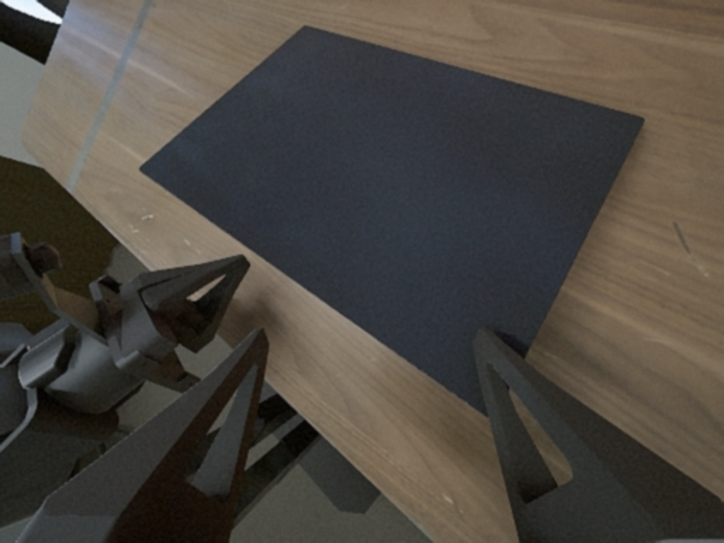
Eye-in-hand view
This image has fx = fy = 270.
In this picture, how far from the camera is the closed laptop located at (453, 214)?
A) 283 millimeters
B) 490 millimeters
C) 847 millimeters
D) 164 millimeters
D
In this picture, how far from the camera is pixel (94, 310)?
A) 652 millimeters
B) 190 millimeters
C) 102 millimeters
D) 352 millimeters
B
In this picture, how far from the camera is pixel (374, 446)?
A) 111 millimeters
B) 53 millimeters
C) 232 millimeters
C
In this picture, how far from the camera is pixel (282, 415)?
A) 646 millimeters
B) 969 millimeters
A
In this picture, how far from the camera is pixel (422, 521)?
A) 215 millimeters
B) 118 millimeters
A
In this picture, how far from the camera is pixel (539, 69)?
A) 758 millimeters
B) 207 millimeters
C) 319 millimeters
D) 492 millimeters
B
